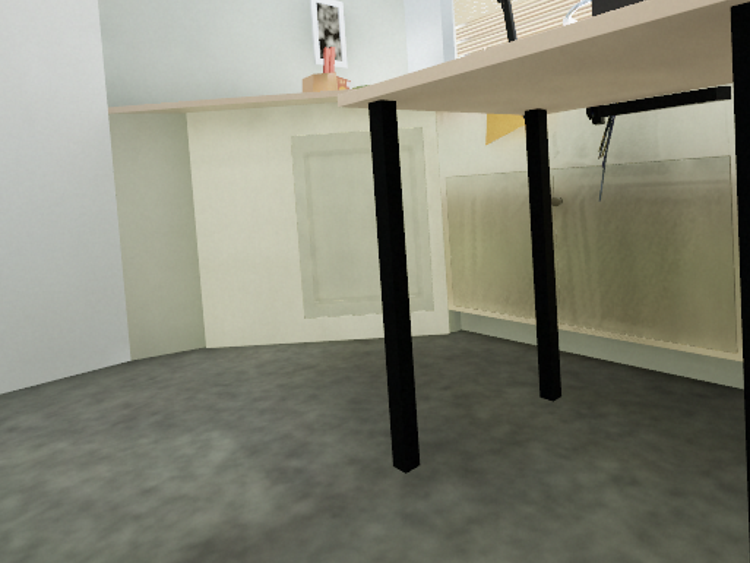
Check whether the width of the cabinet door seen at (x=663, y=220) is under 2 feet. (Y/N)

Y.

what depth is the cabinet door seen at (x=663, y=220) at
A rough figure will do. Say it as you would aloud.

Five feet.

